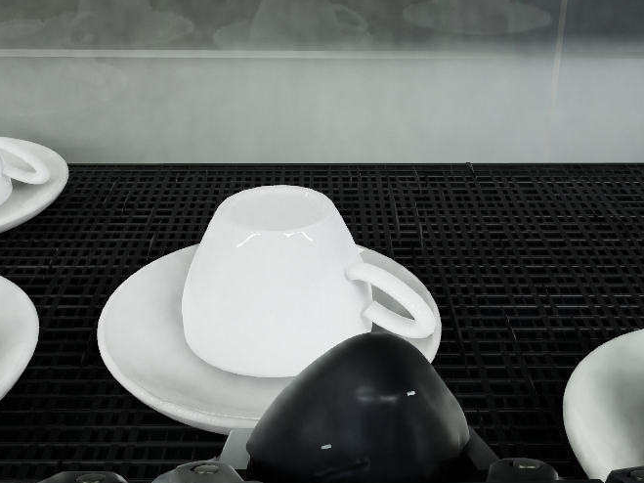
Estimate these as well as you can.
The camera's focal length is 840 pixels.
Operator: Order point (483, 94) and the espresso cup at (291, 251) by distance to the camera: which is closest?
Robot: The espresso cup at (291, 251)
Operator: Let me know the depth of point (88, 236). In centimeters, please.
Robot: Around 39 cm
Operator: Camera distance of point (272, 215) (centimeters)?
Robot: Around 28 cm
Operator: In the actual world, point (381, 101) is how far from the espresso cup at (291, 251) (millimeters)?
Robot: Around 205 mm
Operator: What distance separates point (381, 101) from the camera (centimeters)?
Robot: Around 46 cm
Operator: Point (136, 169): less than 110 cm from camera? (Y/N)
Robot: Y
